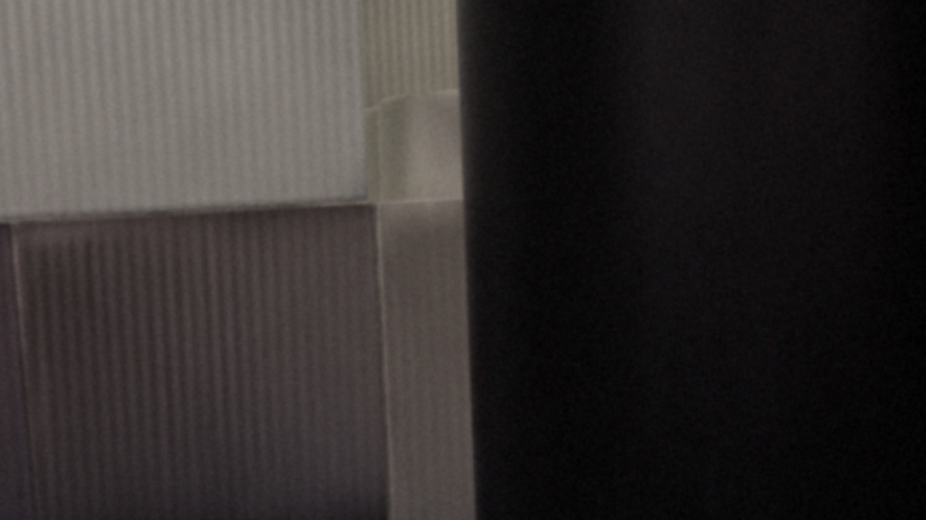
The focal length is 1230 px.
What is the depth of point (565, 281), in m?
0.22
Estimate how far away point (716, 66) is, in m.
0.19
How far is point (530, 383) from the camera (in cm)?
23.4
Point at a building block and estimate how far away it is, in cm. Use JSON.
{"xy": [207, 403], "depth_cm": 52.5}
